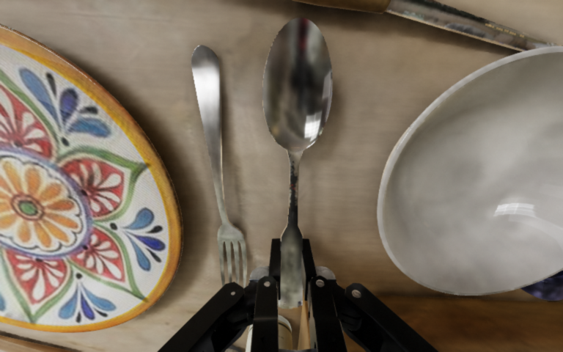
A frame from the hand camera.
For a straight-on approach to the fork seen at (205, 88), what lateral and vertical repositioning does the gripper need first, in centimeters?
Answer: 6.0 cm left and 11.9 cm up.
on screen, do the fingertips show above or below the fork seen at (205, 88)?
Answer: Below.
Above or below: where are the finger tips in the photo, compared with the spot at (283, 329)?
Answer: Above.
